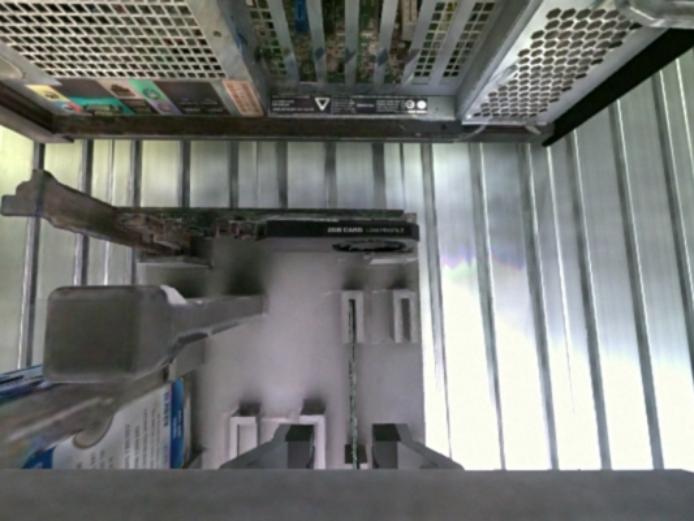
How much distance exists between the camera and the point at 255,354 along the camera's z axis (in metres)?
0.226

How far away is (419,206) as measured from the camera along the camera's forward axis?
0.805 ft

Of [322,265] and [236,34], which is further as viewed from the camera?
[322,265]

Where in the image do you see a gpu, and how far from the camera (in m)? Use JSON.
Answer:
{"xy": [302, 233], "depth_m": 0.156}

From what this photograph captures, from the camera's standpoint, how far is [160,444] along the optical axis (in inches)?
7.11

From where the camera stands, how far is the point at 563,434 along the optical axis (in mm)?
229

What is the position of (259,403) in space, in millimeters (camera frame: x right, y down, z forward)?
(-65, 105, 223)

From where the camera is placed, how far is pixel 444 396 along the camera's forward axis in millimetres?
243

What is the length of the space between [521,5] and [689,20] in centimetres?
6.5

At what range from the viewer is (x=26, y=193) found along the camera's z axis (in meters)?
0.111

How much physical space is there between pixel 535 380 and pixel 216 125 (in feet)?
1.028

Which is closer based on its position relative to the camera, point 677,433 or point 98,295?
point 98,295

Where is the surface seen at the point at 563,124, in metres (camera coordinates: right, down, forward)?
(0.160, -0.101, 0.223)

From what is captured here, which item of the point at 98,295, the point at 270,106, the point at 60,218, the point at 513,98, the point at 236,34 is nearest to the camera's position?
the point at 98,295

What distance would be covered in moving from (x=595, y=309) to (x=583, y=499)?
0.225 metres

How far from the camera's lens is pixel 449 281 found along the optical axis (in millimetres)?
240

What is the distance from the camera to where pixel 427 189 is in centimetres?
25.9

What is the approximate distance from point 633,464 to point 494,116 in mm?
284
